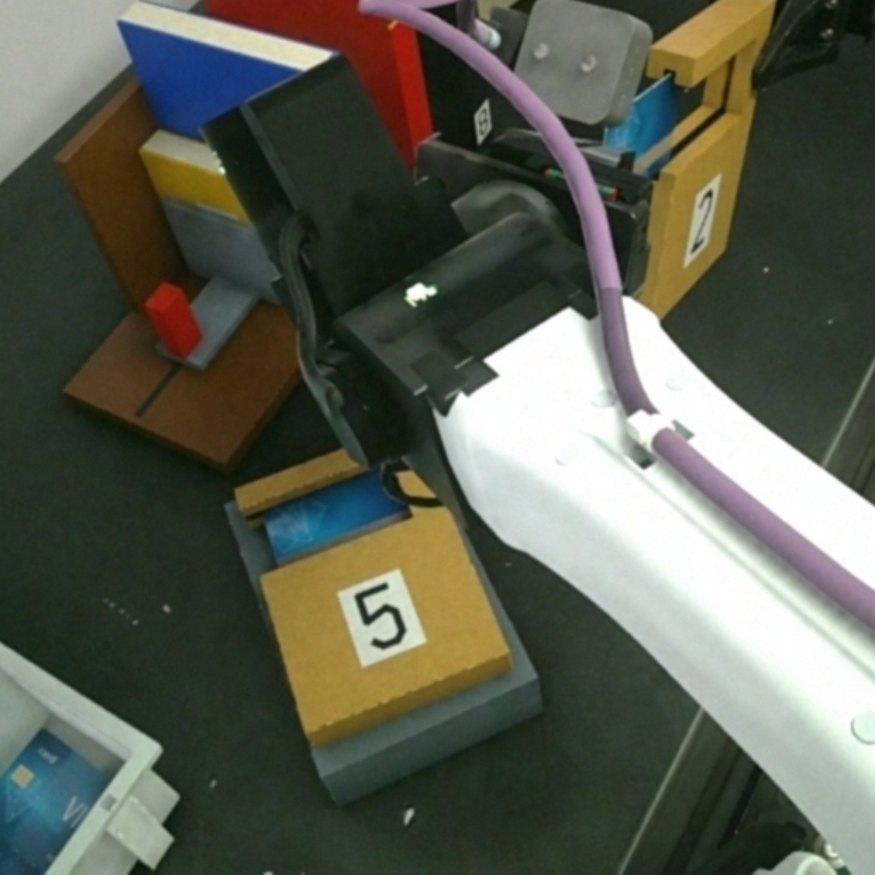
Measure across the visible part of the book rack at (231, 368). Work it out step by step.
Real size ≈ 20.3 cm
Edges: (71, 196), (256, 440)
Size in pixels = sqrt((256 - 71)^2 + (440 - 196)^2) = 306 px
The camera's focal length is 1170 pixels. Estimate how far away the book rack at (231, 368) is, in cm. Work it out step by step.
Distance from the camera = focal length * real size / size in pixels = 1170 * 20.3 / 306 = 77.6 cm
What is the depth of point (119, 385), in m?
0.828
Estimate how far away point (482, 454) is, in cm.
29.6
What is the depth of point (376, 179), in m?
0.376
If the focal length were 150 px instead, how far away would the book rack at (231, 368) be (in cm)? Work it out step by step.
Distance from the camera = focal length * real size / size in pixels = 150 * 20.3 / 306 = 10.0 cm
